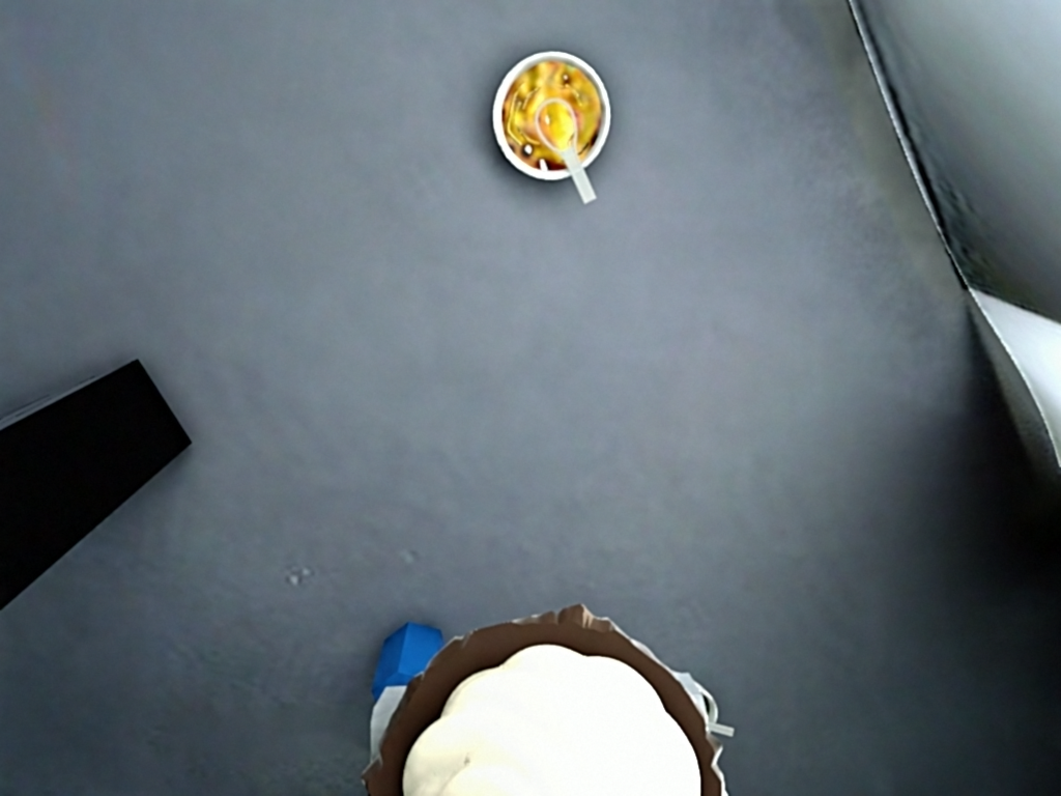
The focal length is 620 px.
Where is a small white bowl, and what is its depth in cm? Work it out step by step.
Location: (549, 97)
Edges: (494, 114), (607, 134)
Span in pixels = √((607 − 494)² + (134 − 114)²) = 115 px
Real span ≈ 3.9 cm
Distance from the camera = focal length × real span / span in pixels = 620 × 3.9 / 115 = 21.0 cm
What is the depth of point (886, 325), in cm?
26.1
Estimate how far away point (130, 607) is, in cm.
29.6
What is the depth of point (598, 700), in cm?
9.7
